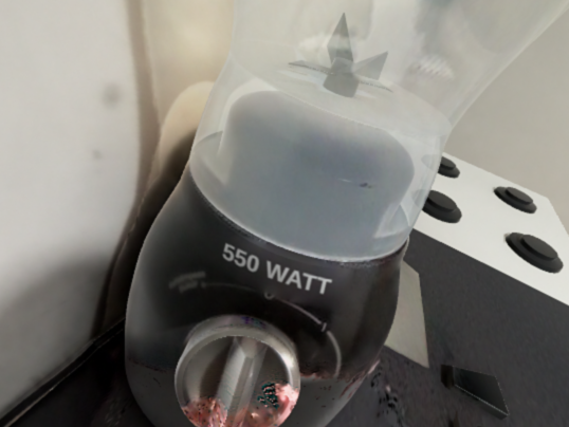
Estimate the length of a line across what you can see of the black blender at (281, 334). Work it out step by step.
Real size: about 13.3 cm
Opposite edges: (137, 261), (365, 377)
Size in pixels = sqrt((365 - 137)^2 + (377 - 261)^2) = 256 px
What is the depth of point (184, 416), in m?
0.17
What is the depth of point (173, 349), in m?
0.15
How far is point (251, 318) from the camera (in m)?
0.14
